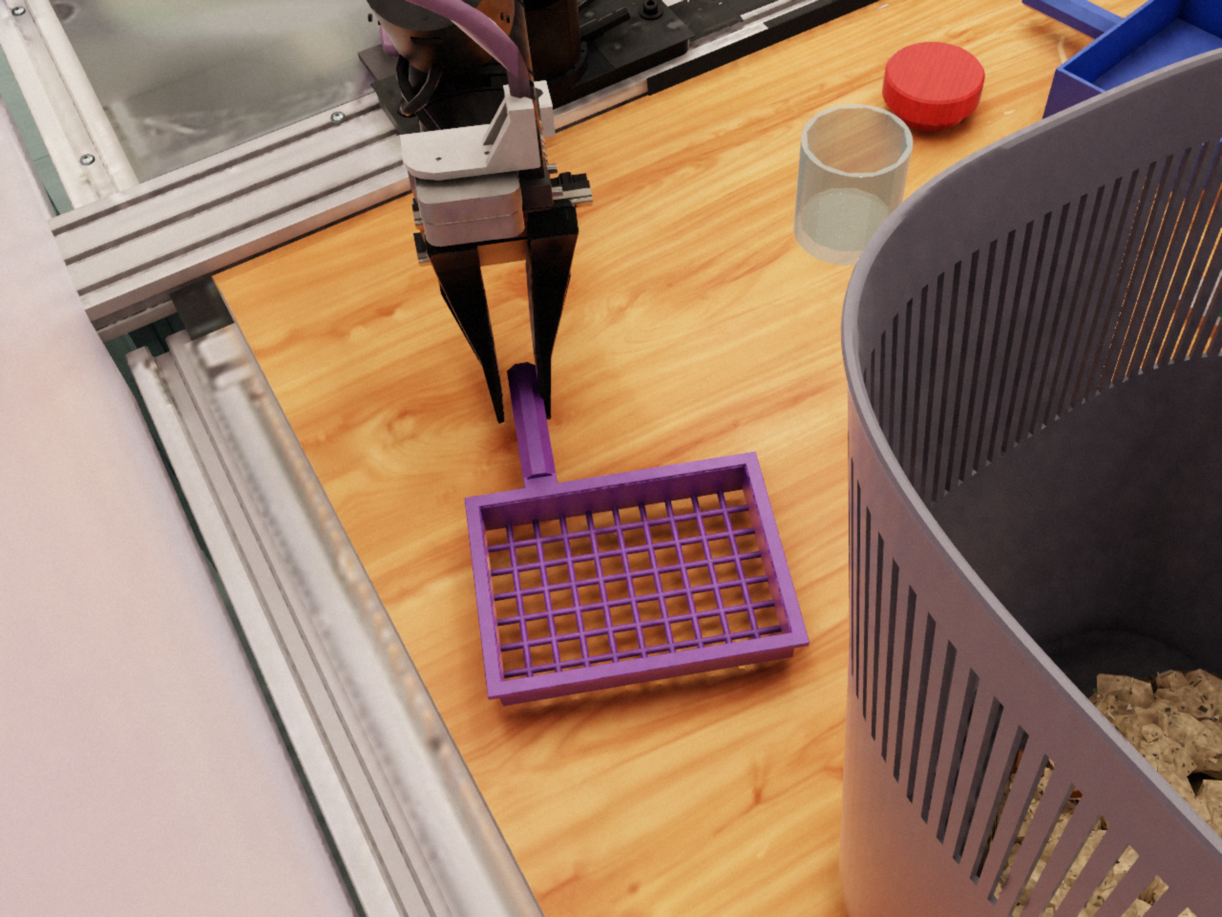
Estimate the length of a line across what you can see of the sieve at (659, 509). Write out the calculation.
Real span ≈ 14.1 cm
Edge pixels: (469, 541), (766, 491)
Span in pixels = √((766 - 469)² + (541 - 491)²) = 301 px
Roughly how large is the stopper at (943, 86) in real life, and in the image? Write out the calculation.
Real span ≈ 6.0 cm
Edge pixels: (882, 86), (983, 86)
Span in pixels = 983 - 882 = 101 px
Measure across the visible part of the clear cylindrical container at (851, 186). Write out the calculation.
Real span ≈ 8.8 cm
Edge pixels: (845, 265), (859, 104)
Span in pixels = √((859 - 845)² + (265 - 104)²) = 162 px
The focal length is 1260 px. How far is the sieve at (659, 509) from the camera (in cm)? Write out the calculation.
Depth = focal length · real span / span in pixels = 1260 · 14.1 / 301 = 59.0 cm
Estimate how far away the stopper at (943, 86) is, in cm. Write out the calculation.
Depth = focal length · real span / span in pixels = 1260 · 6.0 / 101 = 74.9 cm
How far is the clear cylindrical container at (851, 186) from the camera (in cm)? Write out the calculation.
Depth = focal length · real span / span in pixels = 1260 · 8.8 / 162 = 68.4 cm
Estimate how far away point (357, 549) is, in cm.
62.2
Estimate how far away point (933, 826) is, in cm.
33.5
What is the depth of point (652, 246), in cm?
73.4
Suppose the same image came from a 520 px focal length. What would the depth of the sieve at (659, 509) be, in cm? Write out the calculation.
Depth = focal length · real span / span in pixels = 520 · 14.1 / 301 = 24.4 cm
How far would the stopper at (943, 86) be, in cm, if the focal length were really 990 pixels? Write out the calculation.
Depth = focal length · real span / span in pixels = 990 · 6.0 / 101 = 58.8 cm
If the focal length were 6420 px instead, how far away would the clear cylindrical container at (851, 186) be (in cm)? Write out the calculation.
Depth = focal length · real span / span in pixels = 6420 · 8.8 / 162 = 348.7 cm
